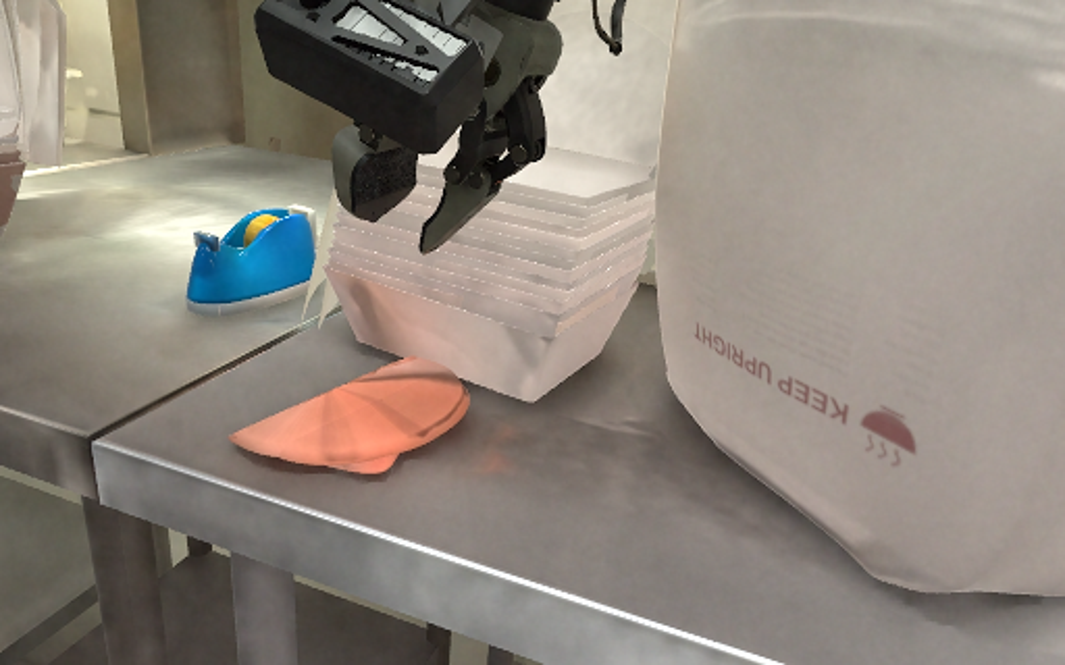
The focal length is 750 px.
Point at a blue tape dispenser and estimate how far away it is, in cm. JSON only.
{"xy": [240, 277], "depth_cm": 56.5}
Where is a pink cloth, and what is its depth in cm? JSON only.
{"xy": [306, 431], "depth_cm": 39.9}
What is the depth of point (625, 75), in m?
0.544
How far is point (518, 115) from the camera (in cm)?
32.5
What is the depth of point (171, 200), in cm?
86.7
